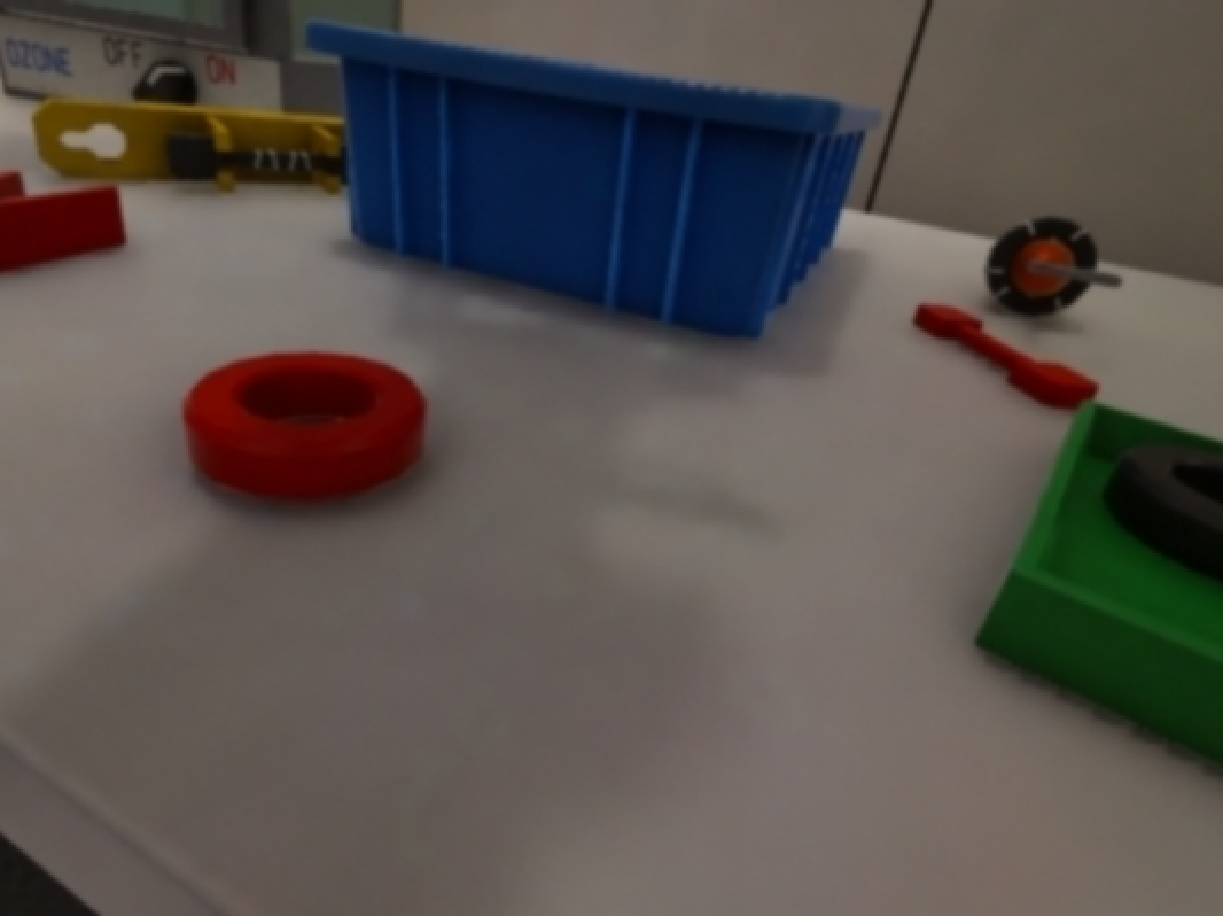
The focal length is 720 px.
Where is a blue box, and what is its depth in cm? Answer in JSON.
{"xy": [668, 249], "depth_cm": 23.0}
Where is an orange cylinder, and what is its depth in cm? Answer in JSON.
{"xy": [1052, 255], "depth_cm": 30.7}
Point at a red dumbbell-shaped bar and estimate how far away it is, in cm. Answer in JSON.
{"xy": [1033, 382], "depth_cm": 22.8}
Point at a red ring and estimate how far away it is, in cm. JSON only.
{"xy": [239, 402], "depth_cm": 13.3}
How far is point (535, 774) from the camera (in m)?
0.08
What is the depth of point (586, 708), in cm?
9.4
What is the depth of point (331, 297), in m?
0.22
